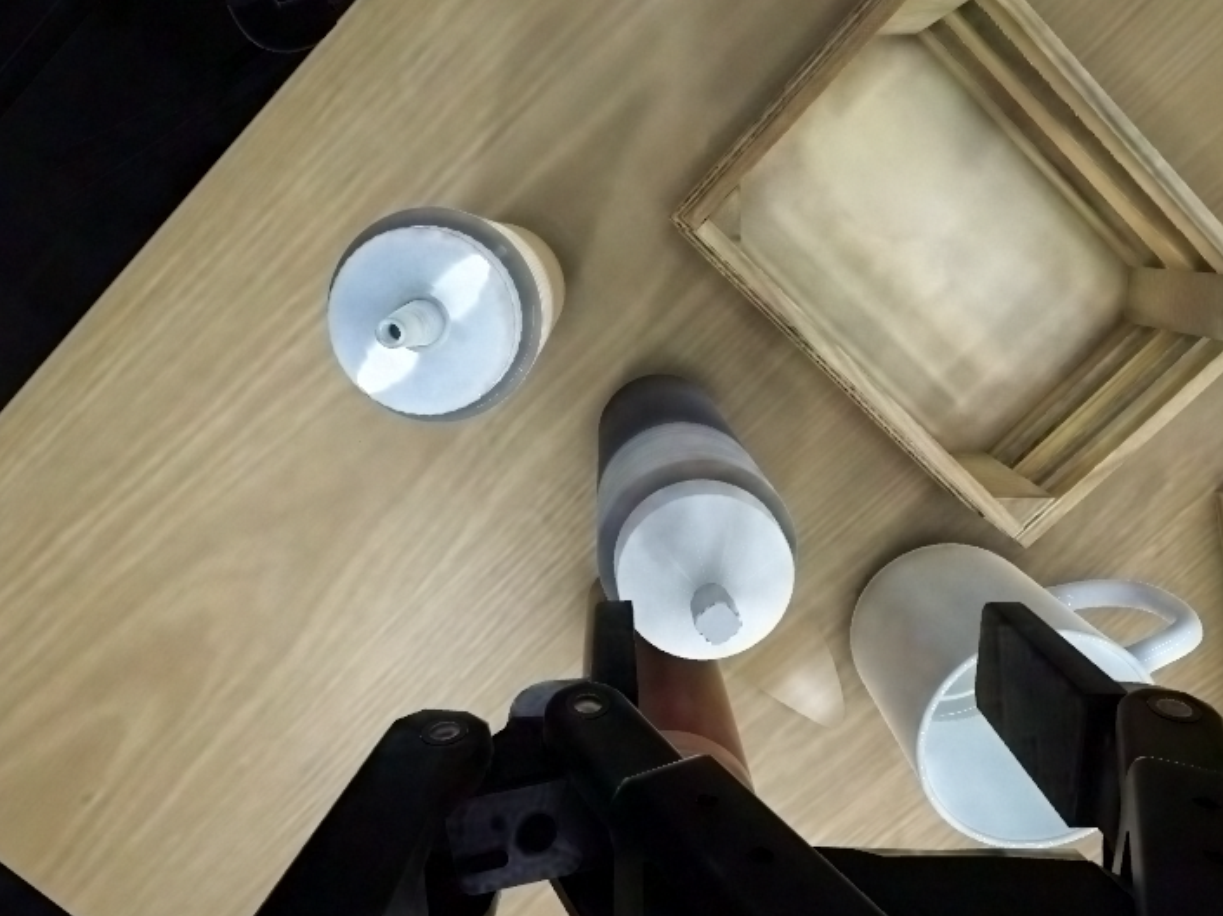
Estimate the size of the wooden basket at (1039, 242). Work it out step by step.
Actual size ≈ 16.3 cm
Edges: (805, 64), (1150, 437)
Size in the image = sqrt((1150 - 805)^2 + (437 - 64)^2) = 508 px
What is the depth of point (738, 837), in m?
0.082
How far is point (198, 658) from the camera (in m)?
0.367
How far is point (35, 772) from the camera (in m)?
0.380
